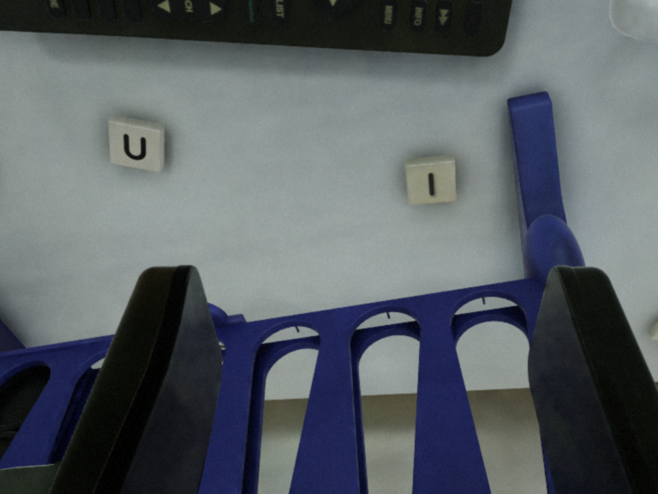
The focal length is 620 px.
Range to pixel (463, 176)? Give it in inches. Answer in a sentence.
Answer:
In camera coordinates, pixel (463, 176) has a depth of 9.5 inches.
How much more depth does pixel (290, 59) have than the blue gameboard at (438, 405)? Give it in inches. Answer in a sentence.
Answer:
The depth of pixel (290, 59) exceeds that of the blue gameboard at (438, 405) by 1.5 inches.
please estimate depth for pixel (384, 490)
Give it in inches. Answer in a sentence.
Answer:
The estimated depth of pixel (384, 490) from the camera is 14.0 inches.
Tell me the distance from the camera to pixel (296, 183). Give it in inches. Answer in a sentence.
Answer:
Pixel (296, 183) lies at roughly 9.8 inches from the camera.
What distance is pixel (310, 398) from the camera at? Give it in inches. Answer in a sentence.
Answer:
Measured from the camera, pixel (310, 398) is 7.6 inches away.
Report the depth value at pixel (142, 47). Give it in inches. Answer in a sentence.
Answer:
Looking through the camera, pixel (142, 47) is about 8.6 inches away.
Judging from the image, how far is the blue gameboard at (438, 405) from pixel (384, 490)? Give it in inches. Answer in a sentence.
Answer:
The vector from the blue gameboard at (438, 405) to pixel (384, 490) has a length of 8.0 inches.
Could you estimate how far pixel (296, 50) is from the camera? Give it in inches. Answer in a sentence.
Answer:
Judging by eye, pixel (296, 50) is 8.4 inches from the camera.
